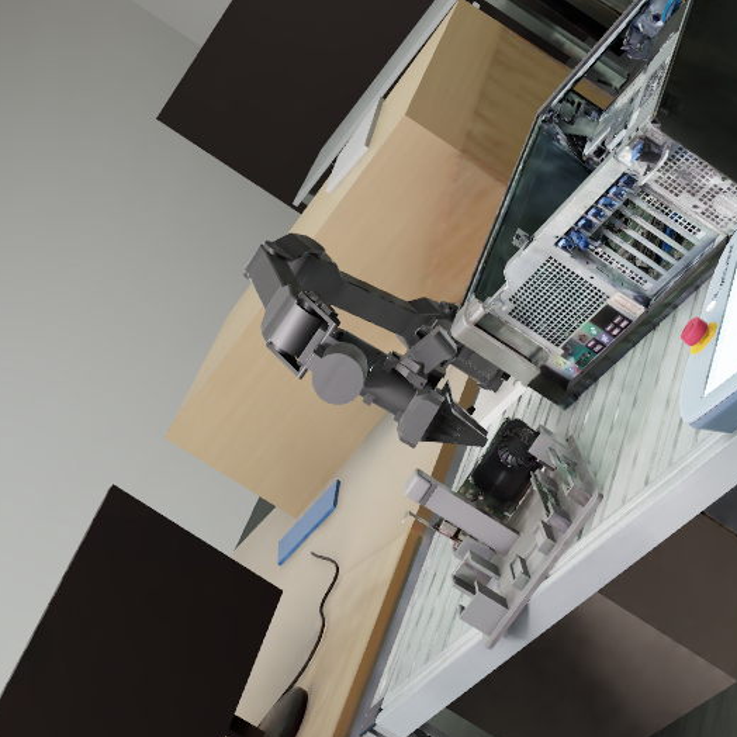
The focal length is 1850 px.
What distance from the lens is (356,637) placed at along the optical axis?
110.77 inches

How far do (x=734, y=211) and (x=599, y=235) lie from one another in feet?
1.522

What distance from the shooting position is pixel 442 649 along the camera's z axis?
212.9cm

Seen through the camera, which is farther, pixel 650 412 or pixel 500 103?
pixel 500 103

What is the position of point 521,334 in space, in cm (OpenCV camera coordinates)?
(18.3, -4.1, 222.3)

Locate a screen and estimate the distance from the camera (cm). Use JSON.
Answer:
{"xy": [146, 627], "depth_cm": 284.7}

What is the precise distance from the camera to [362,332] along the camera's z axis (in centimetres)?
350.3

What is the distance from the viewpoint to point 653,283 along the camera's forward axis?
2100 millimetres

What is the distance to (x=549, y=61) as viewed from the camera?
351.9 cm

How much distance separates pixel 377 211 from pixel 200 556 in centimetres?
74.7

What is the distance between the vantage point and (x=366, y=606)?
9.409 feet

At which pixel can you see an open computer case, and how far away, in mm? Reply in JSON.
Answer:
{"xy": [689, 135], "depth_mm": 1929}

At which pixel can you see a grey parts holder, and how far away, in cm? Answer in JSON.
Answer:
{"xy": [523, 557], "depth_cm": 202.8}

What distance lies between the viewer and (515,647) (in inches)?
79.34

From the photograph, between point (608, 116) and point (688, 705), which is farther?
point (688, 705)

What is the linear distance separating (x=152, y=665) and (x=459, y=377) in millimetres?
760

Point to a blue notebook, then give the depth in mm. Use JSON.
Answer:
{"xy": [289, 543], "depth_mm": 3663}

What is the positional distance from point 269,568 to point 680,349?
6.189 ft

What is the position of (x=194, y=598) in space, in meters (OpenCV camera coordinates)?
(-0.275, 0.364, 2.931)

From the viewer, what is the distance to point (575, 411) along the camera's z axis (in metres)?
2.208

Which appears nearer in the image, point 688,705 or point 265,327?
point 265,327
